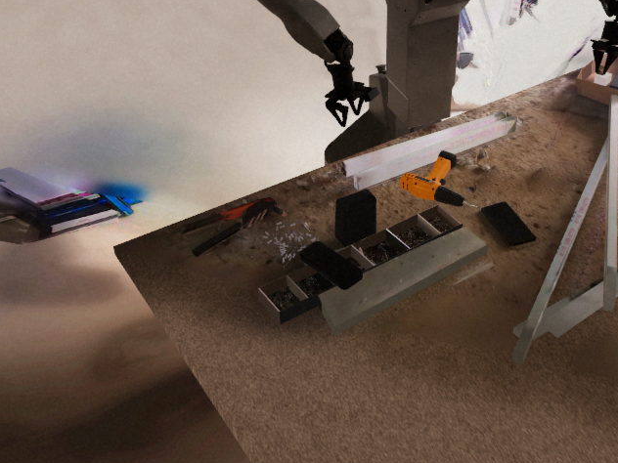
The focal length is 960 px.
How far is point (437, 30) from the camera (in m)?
3.01
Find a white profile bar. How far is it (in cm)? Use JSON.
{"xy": [380, 170], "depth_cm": 268.3}
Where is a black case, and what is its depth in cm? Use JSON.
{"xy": [343, 273], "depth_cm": 231.8}
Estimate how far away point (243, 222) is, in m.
2.55
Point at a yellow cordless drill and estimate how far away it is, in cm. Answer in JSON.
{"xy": [439, 192], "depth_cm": 259.9}
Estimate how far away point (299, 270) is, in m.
2.37
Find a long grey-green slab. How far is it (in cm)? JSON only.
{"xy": [404, 280], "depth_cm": 232.8}
